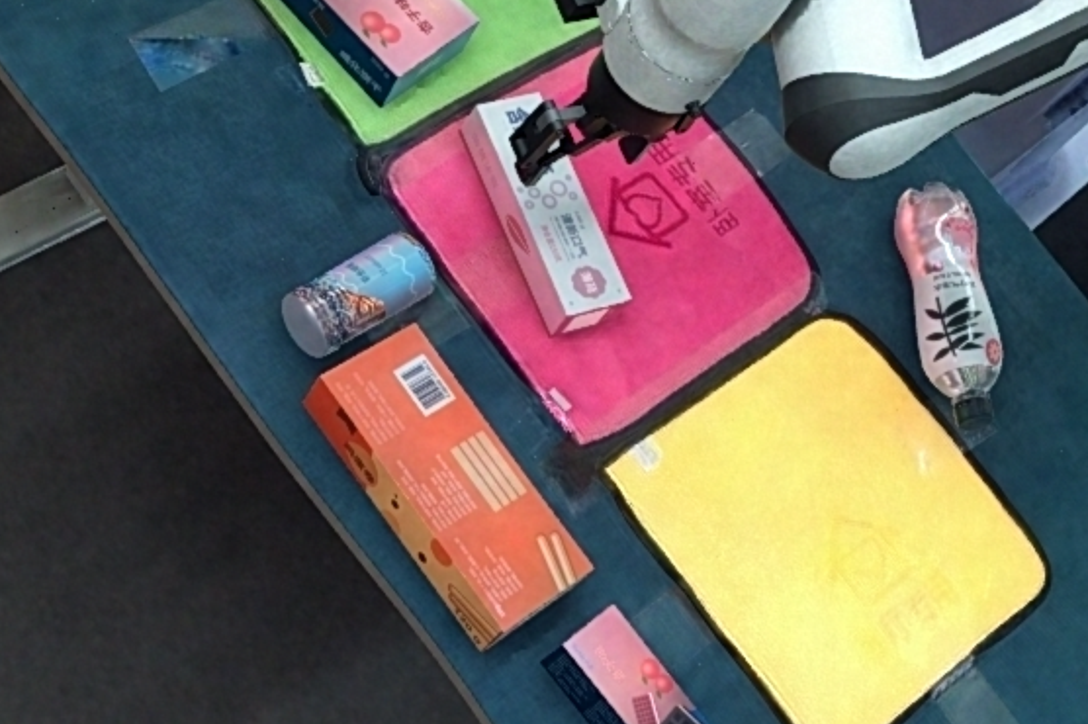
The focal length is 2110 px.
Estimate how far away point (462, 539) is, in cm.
149.0
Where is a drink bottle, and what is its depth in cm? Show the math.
Position in the image: (953, 302)
Endpoints: (926, 183), (971, 396)
Apparent span = √((971 − 926)² + (396 − 183)²) = 218 px
Physical span ≈ 18.9 cm
Distance = focal length × physical span / apparent span = 2110 × 18.9 / 218 = 182.9 cm
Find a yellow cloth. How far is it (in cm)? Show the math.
Position in the image: (863, 478)
Endpoints: (733, 366), (906, 719)
Apparent span = √((906 − 733)² + (719 − 366)²) = 393 px
Physical span ≈ 30.6 cm
Distance = focal length × physical span / apparent span = 2110 × 30.6 / 393 = 164.3 cm
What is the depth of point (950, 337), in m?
1.722
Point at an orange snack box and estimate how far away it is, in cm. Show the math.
Position in the image: (382, 421)
Endpoints: (355, 356), (538, 612)
Apparent span = √((538 − 355)² + (612 − 356)²) = 315 px
Physical span ≈ 22.6 cm
Distance = focal length × physical span / apparent span = 2110 × 22.6 / 315 = 151.4 cm
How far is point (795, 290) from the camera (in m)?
1.751
